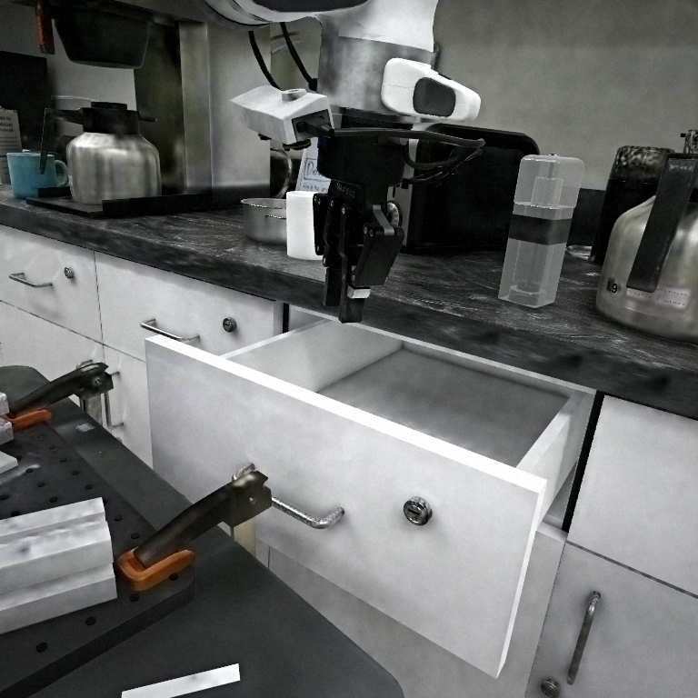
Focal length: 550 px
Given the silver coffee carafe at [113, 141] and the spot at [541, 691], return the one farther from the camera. The silver coffee carafe at [113, 141].
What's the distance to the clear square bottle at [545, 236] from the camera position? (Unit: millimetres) 562 millimetres.
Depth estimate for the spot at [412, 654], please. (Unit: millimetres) 722 millimetres.
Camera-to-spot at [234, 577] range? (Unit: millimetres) 359 millimetres.
